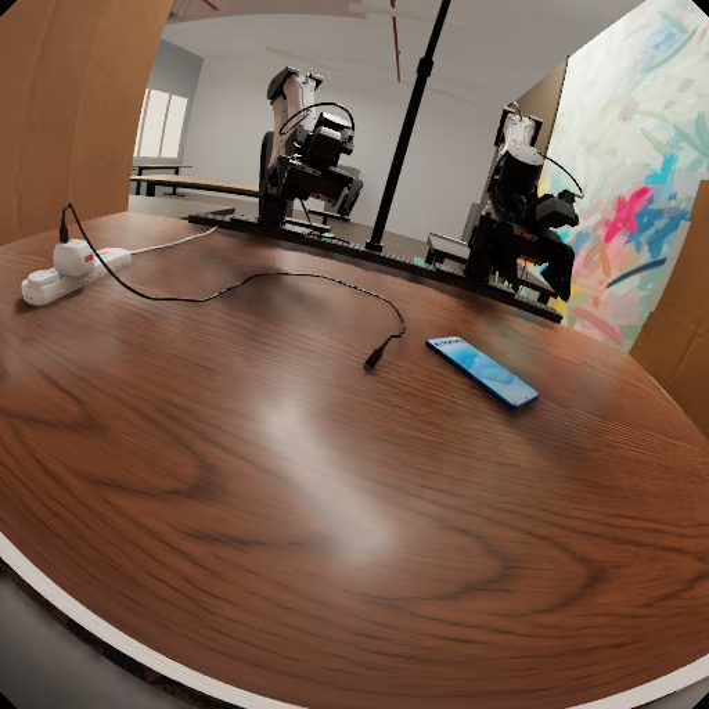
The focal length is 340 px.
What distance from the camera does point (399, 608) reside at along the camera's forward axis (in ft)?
0.484

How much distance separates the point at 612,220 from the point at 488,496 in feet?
4.421

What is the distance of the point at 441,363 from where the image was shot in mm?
415

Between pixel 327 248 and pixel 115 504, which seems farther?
pixel 327 248

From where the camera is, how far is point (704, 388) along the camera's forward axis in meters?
0.466

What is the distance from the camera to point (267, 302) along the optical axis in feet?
1.487

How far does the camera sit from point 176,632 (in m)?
0.106

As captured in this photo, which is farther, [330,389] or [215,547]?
[330,389]

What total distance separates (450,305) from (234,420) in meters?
0.514

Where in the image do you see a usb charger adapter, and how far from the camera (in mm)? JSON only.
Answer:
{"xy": [74, 255], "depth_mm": 321}

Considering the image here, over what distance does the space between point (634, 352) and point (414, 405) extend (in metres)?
0.880

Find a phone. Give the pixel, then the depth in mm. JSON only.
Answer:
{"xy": [454, 346], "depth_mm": 451}

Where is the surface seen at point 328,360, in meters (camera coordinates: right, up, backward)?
(-0.027, -0.007, -0.358)

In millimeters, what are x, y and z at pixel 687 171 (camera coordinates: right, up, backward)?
(1014, 558, -549)

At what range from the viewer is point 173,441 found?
212 mm

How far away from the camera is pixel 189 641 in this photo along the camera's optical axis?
0.105m

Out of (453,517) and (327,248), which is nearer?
(453,517)

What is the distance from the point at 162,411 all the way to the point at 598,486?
0.411m

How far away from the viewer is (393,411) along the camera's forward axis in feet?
1.006
